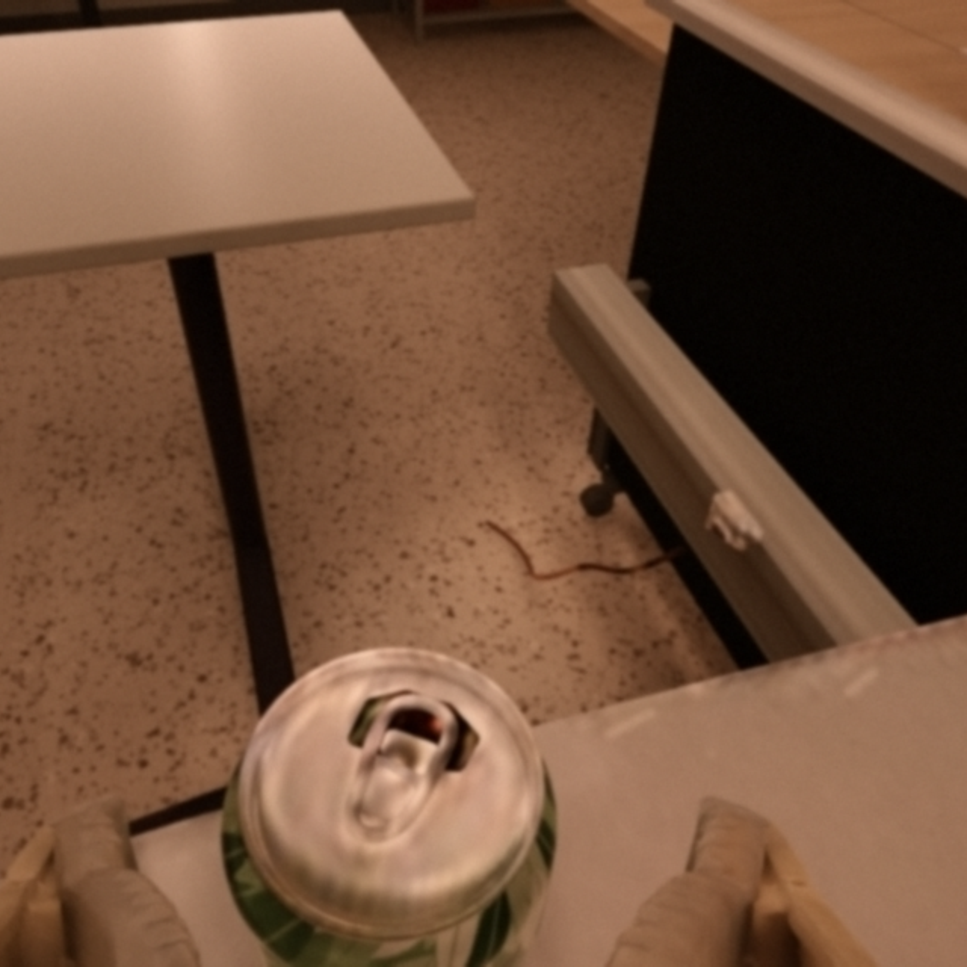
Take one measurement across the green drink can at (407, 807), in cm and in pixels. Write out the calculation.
True span ≈ 5.9 cm
Opposite edges: (223, 807), (555, 807)
Span in the image = 555 − 223 = 332 px
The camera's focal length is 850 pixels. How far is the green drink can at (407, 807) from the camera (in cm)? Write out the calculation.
Distance from the camera = focal length × true span ÷ span in the image = 850 × 5.9 ÷ 332 = 15.1 cm
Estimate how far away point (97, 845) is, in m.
0.13
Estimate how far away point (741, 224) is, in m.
1.01
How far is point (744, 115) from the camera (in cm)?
96.6
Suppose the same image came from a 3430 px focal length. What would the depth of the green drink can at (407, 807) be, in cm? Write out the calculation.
Distance from the camera = focal length × true span ÷ span in the image = 3430 × 5.9 ÷ 332 = 61.0 cm
